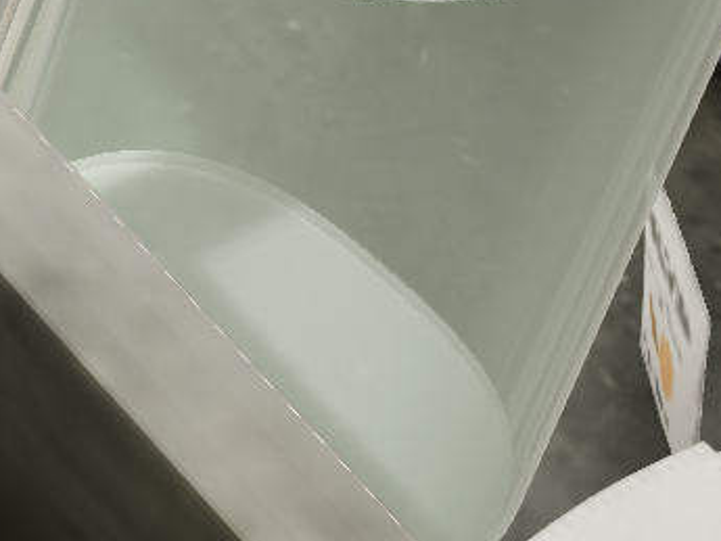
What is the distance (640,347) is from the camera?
789mm

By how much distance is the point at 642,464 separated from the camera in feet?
2.538

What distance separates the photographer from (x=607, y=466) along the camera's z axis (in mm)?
772

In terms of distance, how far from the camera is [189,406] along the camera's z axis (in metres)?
0.640

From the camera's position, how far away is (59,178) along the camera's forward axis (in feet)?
2.171

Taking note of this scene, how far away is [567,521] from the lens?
72.0 cm

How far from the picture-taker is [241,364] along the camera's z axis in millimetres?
646

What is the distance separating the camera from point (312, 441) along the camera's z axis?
639 millimetres

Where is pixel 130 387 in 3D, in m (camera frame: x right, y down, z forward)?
(-0.031, 0.016, 0.640)

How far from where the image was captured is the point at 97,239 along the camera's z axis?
2.152 ft
